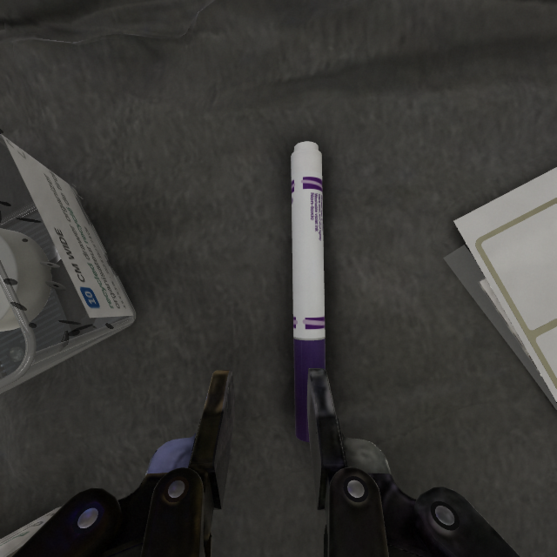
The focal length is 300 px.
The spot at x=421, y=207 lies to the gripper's right.
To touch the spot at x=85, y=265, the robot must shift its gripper 7.7cm to the left, 4.1cm up and 2.7cm forward.
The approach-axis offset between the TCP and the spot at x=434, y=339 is 3.4cm.
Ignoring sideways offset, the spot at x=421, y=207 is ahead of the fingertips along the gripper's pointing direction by 6.3cm.
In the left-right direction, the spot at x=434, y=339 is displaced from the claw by 8.1cm to the right.
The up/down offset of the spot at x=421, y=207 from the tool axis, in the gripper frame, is 5.7cm up.
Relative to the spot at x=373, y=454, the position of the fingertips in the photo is higher.
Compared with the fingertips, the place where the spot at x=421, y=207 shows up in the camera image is higher.
